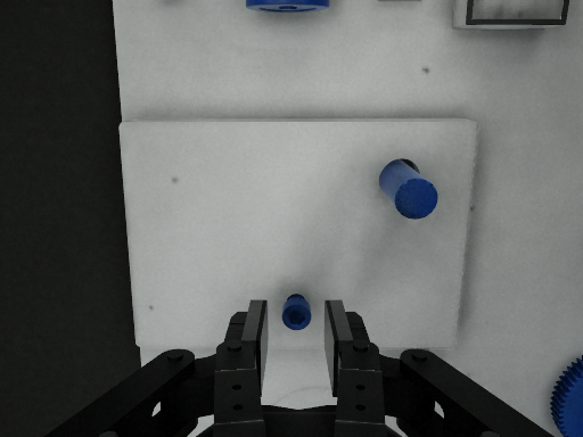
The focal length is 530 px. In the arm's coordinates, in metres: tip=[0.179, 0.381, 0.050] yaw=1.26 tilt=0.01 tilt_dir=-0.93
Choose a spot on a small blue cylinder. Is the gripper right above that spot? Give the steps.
Small blue cylinder: at (295, 319)
Where the gripper would land: (296, 308)
Offset right in the image ≈ -0.001 m
Offset up in the image ≈ -0.008 m
Image right, in the arm's axes = (cos(yaw), sin(yaw)) = (cos(1.26), sin(1.26)) = (0.306, 0.952)
Image up, in the arm's axes = (-sin(yaw), cos(yaw)) = (-0.952, 0.306)
Move = offset right × image right + offset up × image up = -0.001 × (0.306, 0.952) + (-0.008) × (-0.952, 0.306) = (0.007, -0.003) m
New position = tip + move = (0.179, 0.381) + (0.007, -0.003) = (0.186, 0.378) m
Distance to move = √(0.007² + (-0.003)²) = 0.008 m
Lined up (within 0.02 m)? 0.008 < 0.02, so yes
